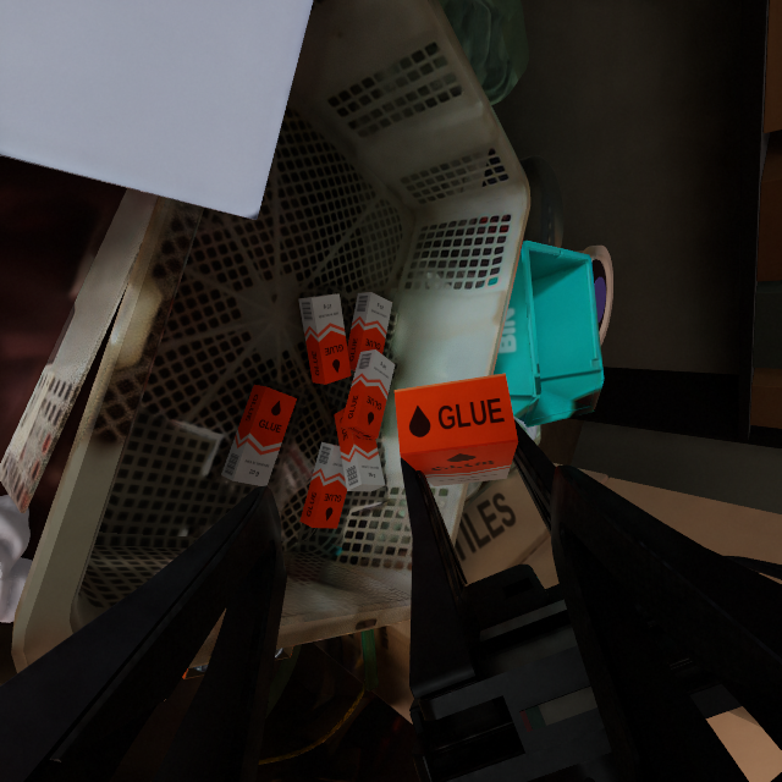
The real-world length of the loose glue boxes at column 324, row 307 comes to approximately 9.3 cm.
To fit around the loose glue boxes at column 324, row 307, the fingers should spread 4.4 cm.
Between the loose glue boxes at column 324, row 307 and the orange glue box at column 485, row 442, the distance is 34.2 cm.
